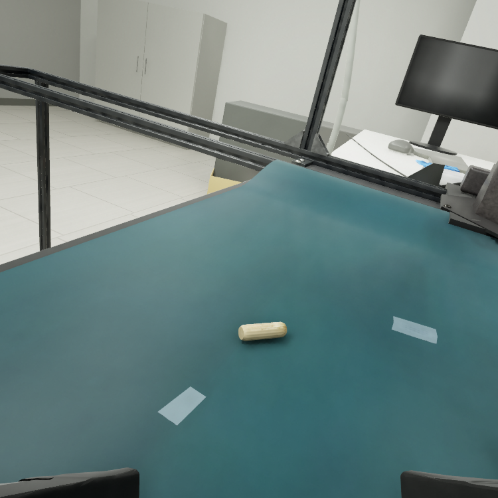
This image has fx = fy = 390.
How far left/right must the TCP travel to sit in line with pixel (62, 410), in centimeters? left 7.1cm
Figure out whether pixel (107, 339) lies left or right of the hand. left
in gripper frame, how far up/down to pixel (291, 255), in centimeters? up 5.9cm
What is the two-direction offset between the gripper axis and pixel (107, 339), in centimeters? left 6.8cm; up 1.7cm
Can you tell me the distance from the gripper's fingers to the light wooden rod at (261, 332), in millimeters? 105mm
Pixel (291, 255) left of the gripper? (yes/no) no
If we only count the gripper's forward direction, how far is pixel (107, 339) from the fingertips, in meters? 0.084m
